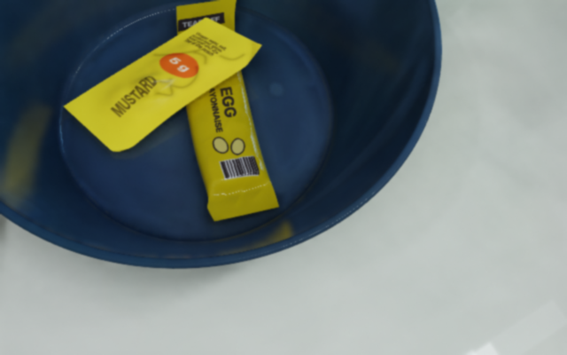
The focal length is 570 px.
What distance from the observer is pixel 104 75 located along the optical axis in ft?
0.847

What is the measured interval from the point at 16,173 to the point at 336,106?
13.3 cm

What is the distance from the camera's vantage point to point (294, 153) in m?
0.250

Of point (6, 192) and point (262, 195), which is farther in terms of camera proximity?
point (262, 195)

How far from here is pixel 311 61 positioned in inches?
10.57

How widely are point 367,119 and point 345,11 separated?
53 millimetres

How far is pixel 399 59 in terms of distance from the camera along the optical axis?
0.716 feet

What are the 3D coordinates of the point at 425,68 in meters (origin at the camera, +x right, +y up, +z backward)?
(0.050, 0.038, -0.200)

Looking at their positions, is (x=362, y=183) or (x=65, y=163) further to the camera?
(x=65, y=163)

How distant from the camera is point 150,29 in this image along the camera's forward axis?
270 millimetres

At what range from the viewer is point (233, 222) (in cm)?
23.5

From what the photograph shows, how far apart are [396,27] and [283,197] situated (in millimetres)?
82

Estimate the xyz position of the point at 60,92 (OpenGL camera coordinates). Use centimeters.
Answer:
(-9.7, 3.7, -24.9)

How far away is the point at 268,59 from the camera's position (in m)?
0.268

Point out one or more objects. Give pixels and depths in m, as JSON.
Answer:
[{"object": "mustard packet", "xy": [102, 109], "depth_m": 0.244}, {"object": "yellow packet", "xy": [213, 143], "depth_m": 0.240}]

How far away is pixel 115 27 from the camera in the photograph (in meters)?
0.266

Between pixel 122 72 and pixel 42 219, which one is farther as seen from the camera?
pixel 122 72

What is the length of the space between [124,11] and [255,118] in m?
0.080
